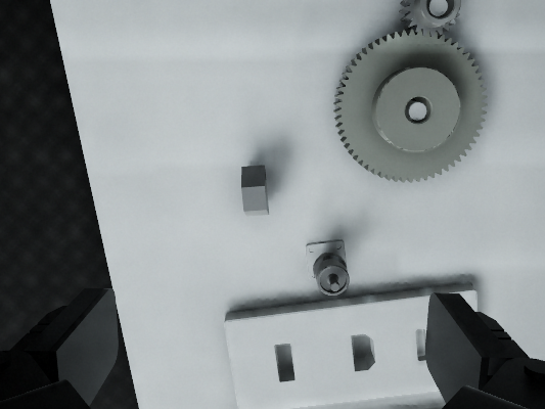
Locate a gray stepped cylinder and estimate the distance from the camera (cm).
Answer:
(323, 266), 21.6 cm

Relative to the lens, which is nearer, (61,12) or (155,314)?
(61,12)

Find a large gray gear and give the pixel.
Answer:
(407,59)

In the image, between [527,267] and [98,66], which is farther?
[527,267]

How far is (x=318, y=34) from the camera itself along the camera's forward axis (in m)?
0.219

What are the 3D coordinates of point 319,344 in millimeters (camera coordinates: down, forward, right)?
(65, 242, 22)

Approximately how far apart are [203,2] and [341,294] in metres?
0.143

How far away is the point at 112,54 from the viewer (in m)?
0.221

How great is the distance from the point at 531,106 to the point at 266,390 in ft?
0.575

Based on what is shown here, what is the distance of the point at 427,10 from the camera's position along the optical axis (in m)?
0.197

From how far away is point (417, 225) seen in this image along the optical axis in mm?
238

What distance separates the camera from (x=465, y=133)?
8.58 inches

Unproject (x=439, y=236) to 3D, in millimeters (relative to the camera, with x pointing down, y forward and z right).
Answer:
(15, 239, 76)

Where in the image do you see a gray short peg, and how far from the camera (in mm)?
[254,197], 208 mm

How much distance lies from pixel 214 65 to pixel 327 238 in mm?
91

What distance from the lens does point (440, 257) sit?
241 millimetres

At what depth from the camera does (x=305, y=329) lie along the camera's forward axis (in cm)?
24.1

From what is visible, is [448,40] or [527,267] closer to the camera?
[448,40]

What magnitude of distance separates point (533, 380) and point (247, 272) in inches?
6.31

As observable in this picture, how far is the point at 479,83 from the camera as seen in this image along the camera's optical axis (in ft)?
0.699
